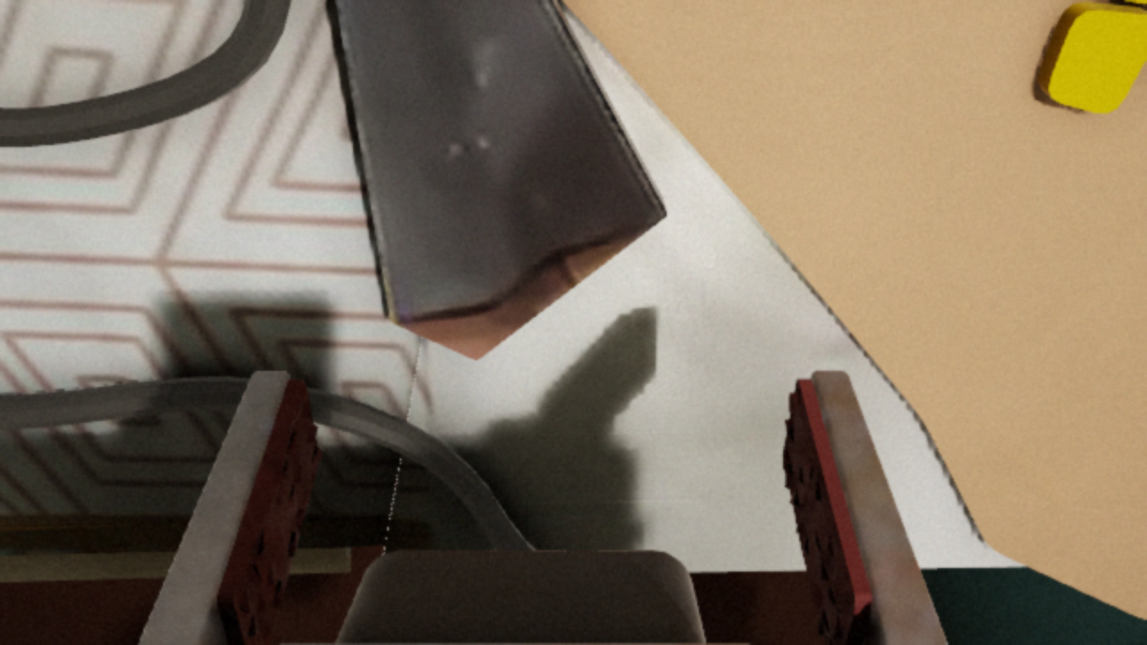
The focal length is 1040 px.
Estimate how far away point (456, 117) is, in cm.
17.5
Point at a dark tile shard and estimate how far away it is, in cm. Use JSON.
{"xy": [456, 95], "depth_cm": 17.2}
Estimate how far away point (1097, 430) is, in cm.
24.4
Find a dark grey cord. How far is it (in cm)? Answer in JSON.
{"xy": [250, 52], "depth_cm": 16.5}
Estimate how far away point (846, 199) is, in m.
0.198
